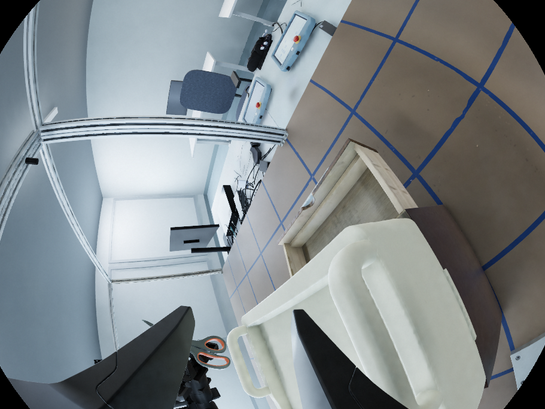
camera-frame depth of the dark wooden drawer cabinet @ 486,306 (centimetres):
16.8
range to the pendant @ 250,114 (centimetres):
115.7
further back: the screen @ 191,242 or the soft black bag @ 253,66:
screen
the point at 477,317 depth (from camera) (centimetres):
14.5
